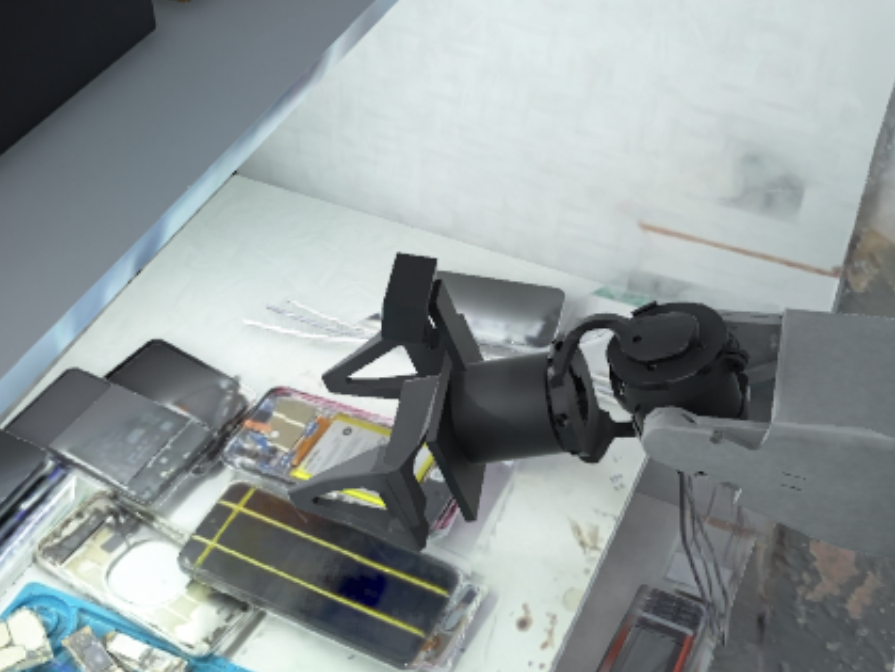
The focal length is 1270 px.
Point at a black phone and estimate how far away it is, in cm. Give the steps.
Location: (348, 564)
Endpoints: (202, 519), (441, 624)
Apparent size = sqrt((441 - 202)^2 + (624 - 519)^2) = 261 px
True size: about 17.4 cm
Depth = focal length * true size / apparent size = 1270 * 17.4 / 261 = 84.7 cm
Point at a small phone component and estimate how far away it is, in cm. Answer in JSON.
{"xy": [143, 656], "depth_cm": 79.4}
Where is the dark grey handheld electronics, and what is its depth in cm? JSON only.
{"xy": [648, 651], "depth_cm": 103.1}
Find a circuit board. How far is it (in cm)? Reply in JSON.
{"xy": [5, 656], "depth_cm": 79.0}
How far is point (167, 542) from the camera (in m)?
0.869
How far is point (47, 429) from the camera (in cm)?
91.0
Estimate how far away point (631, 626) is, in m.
1.051
